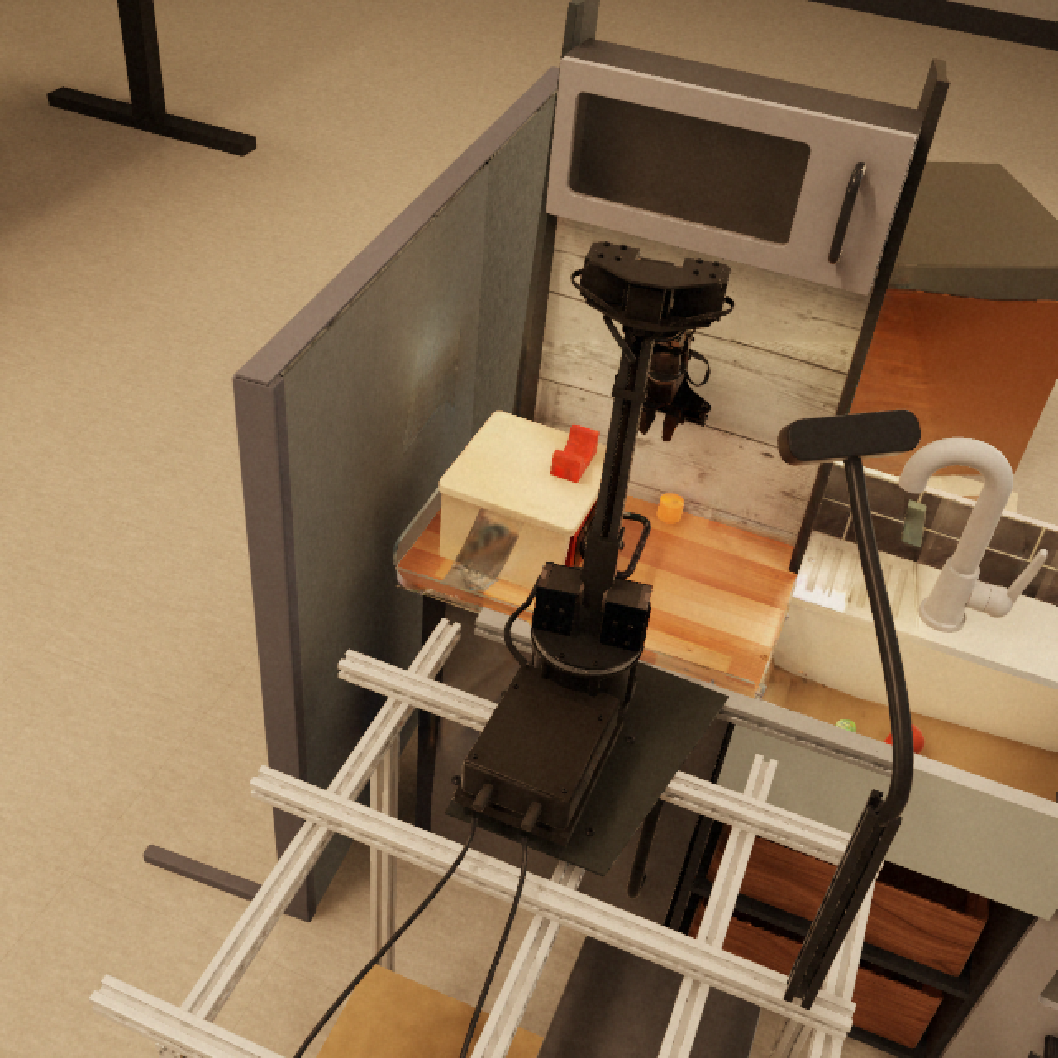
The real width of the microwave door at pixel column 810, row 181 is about 149 millimeters.
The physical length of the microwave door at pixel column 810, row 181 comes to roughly 317 millimeters.
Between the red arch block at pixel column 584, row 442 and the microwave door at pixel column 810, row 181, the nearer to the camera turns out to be the microwave door.
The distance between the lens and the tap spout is 1107 millimeters.
